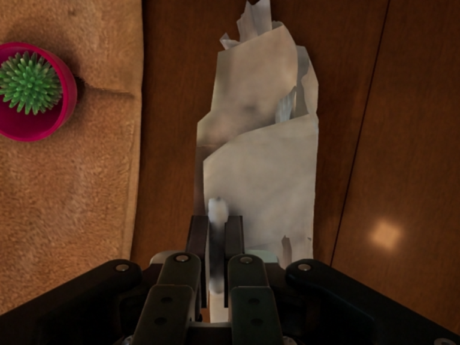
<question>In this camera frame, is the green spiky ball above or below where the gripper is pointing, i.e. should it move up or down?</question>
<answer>Up.</answer>
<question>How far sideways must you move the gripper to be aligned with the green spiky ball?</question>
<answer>Left 11.7 centimeters.</answer>
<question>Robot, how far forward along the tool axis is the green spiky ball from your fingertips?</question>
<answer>Approx. 10.4 centimeters.</answer>
